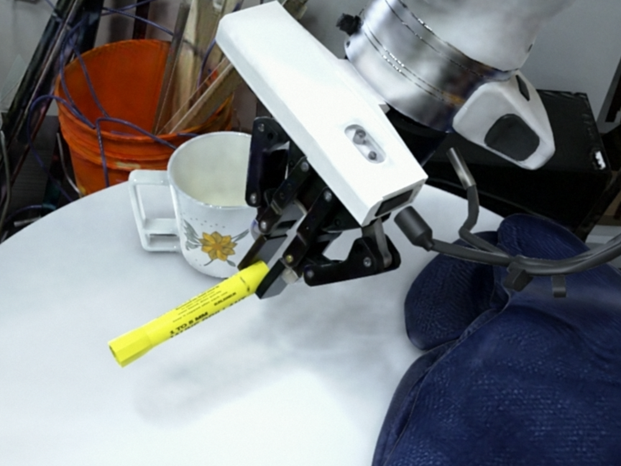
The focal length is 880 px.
[request] What distance separates the yellow marker near (240, 285) from the camera?
[reply] about 0.582m
[request] What's the depth of pixel (438, 3) in this frame?
[reply] about 0.432m
[request] Which is the closer of the two, pixel (451, 59) or pixel (240, 184)?
[reply] pixel (451, 59)
[request] Nearer to camera: pixel (388, 433), or pixel (291, 11)?
[reply] pixel (388, 433)
[request] How far back from the lens is pixel (44, 151)?
[reply] about 1.957m
[request] Find the distance between pixel (231, 387) and the camera.
[reply] about 0.648m
[request] For the log: distance between the yellow marker near (240, 285) and pixel (451, 59)?
[reply] about 0.220m
